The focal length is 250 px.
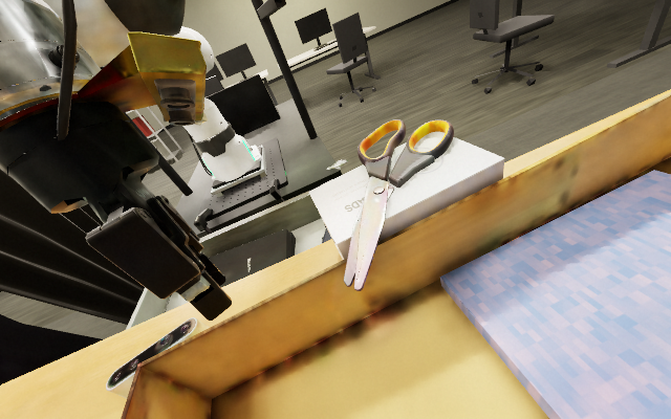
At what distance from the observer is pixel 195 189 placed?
1.005 meters

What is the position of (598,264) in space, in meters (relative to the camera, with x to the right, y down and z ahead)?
(0.183, 0.038, 0.175)

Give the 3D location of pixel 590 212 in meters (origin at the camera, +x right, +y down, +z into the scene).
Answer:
(0.211, 0.002, 0.207)

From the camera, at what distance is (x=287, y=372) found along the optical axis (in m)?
0.204

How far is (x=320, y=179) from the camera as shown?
0.731 metres

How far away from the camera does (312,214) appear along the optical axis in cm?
58.6

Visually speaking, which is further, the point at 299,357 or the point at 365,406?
the point at 299,357

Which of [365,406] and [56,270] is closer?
[365,406]

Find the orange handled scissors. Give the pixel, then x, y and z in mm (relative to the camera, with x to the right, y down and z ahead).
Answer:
(361, 242), at (16, 21, 158)

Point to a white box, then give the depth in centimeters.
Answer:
(419, 191), 18.1 centimeters

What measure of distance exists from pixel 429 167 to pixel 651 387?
0.541ft

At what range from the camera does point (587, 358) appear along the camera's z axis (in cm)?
14.1

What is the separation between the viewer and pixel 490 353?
0.169 metres

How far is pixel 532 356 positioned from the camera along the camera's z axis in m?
0.149

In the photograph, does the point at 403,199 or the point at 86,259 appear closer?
the point at 403,199

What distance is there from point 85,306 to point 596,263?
6.824ft

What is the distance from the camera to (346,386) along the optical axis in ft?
0.599

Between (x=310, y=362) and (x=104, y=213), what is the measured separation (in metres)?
0.180

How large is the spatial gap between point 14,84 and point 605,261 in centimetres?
37.5
